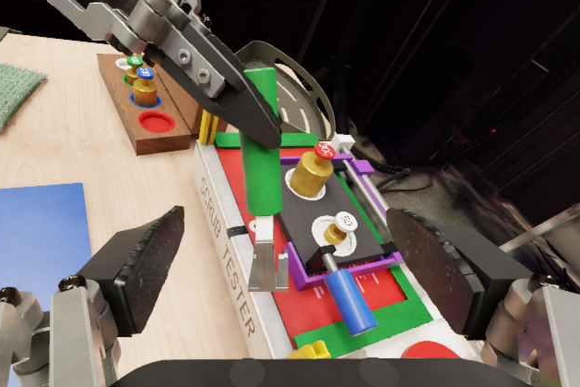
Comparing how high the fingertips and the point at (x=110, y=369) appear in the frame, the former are higher.
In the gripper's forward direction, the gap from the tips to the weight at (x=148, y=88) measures 0.30 m.
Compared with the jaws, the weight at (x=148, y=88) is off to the left.
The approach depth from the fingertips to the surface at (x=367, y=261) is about 0.14 m.
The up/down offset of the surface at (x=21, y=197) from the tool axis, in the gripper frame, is 0.06 m down.
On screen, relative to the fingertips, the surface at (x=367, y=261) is lower.
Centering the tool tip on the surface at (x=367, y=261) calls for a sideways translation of 0.10 m to the right.
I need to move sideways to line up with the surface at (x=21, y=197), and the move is 0.26 m to the left.
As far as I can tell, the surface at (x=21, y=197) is 0.30 m from the camera.
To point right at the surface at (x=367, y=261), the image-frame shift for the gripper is down.
